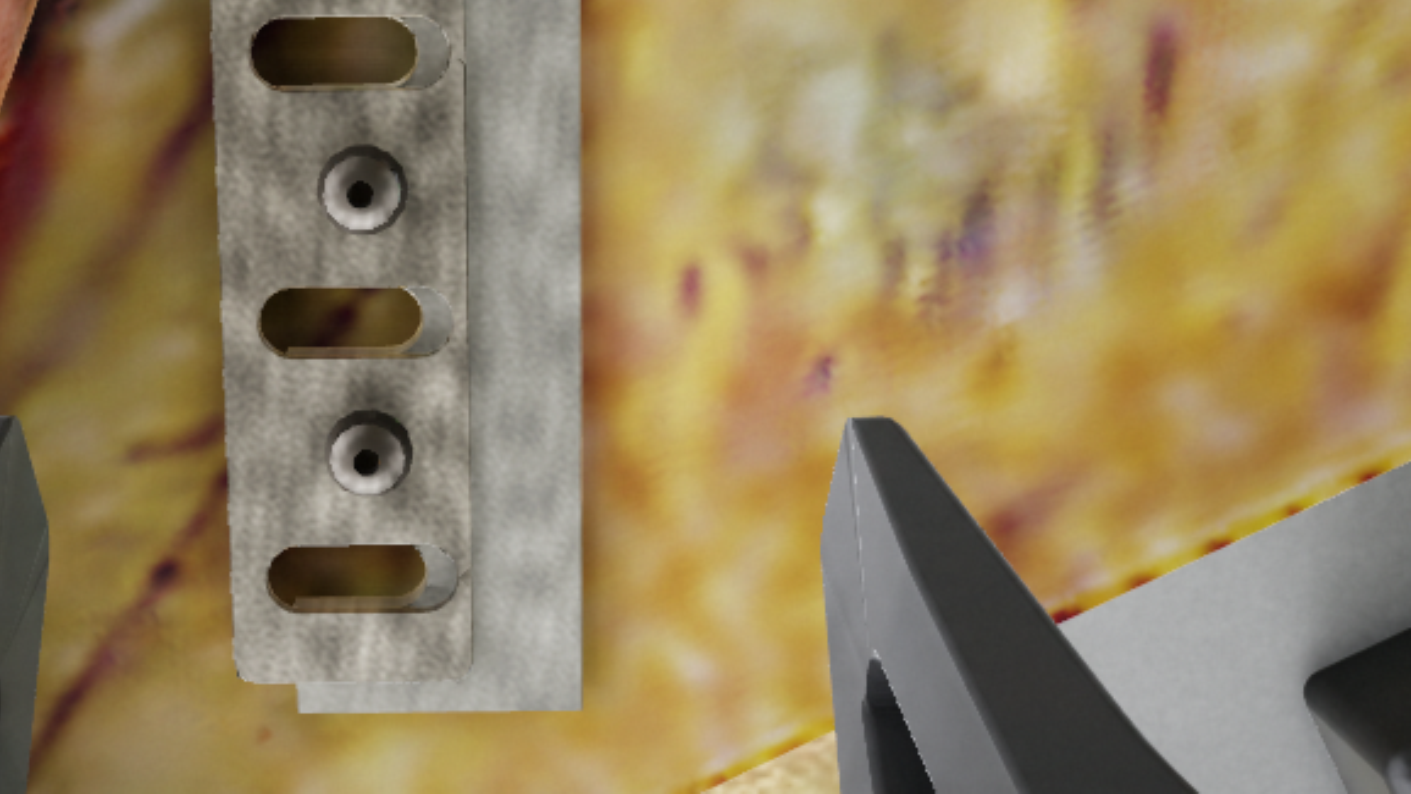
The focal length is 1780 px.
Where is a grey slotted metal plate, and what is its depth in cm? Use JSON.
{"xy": [413, 448], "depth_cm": 17.4}
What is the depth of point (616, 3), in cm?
17.1
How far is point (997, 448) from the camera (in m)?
0.178
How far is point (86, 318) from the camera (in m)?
0.177
